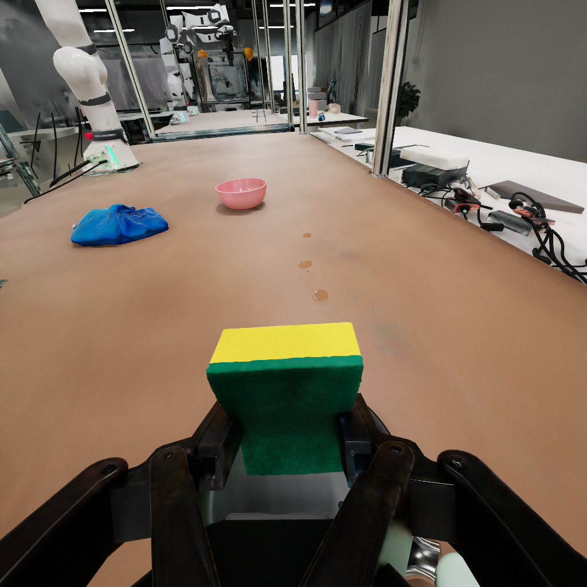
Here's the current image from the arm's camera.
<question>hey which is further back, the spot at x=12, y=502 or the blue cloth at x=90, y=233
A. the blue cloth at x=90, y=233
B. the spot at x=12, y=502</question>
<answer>A</answer>
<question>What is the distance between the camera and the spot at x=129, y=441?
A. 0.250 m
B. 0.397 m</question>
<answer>A</answer>
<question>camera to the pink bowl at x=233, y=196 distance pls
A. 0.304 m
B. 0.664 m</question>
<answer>B</answer>
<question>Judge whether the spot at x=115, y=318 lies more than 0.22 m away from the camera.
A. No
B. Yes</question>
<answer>B</answer>
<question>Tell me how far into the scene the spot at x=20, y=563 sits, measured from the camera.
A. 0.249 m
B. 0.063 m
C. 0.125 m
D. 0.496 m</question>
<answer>B</answer>
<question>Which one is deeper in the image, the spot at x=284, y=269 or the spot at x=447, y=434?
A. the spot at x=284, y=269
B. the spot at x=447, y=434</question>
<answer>A</answer>
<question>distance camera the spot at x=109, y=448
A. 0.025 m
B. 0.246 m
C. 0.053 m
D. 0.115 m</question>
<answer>B</answer>
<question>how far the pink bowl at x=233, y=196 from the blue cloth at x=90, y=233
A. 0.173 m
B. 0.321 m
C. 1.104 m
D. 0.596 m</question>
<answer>B</answer>
